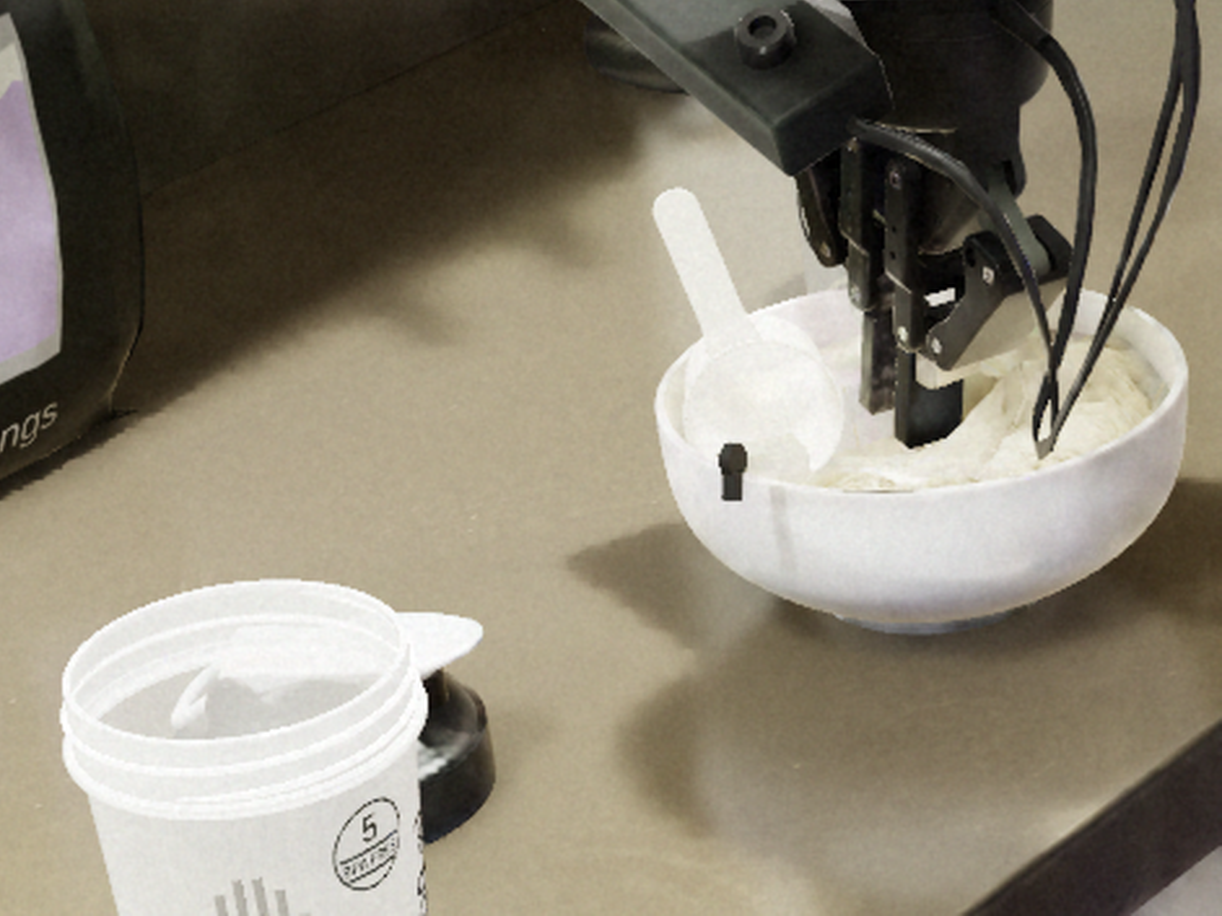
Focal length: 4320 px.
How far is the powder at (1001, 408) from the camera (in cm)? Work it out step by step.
Real span ≈ 2.4 cm
Edges: (972, 441), (1024, 384)
Apparent span = √((1024 - 972)² + (441 - 384)²) = 77 px
Distance = focal length × real span / apparent span = 4320 × 2.4 / 77 = 134.6 cm
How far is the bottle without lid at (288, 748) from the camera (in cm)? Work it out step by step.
Real span ≈ 8.9 cm
Edges: (62, 748), (414, 748)
Apparent span = 414 - 62 = 352 px
Distance = focal length × real span / apparent span = 4320 × 8.9 / 352 = 109.2 cm
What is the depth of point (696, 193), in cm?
169.8
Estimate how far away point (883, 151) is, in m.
1.321
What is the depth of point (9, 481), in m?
1.528
